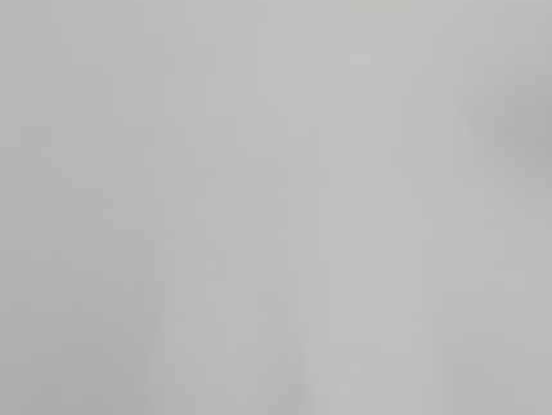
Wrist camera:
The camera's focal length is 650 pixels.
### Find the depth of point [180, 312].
13.6 inches

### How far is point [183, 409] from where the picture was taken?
12.4 inches

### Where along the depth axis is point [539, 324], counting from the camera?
13.2 inches

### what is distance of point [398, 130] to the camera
16.5 inches

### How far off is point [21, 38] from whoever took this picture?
18.9 inches

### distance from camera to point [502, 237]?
14.5 inches

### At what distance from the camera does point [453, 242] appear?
14.5 inches

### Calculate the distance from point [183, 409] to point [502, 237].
7.9 inches

